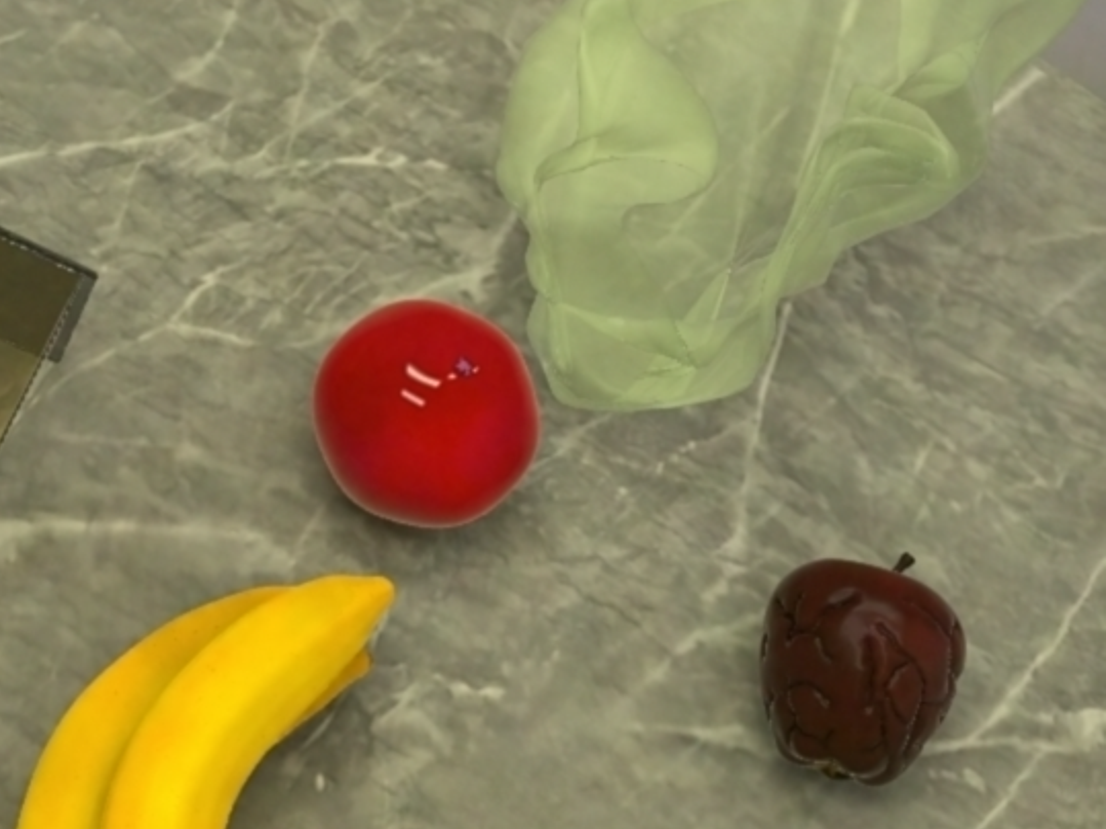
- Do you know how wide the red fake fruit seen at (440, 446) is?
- 7.1 cm
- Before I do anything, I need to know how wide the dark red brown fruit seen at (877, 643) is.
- 6.4 cm
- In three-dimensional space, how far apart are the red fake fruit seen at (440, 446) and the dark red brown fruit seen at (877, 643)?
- 15.1 cm
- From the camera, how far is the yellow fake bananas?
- 55.7 cm
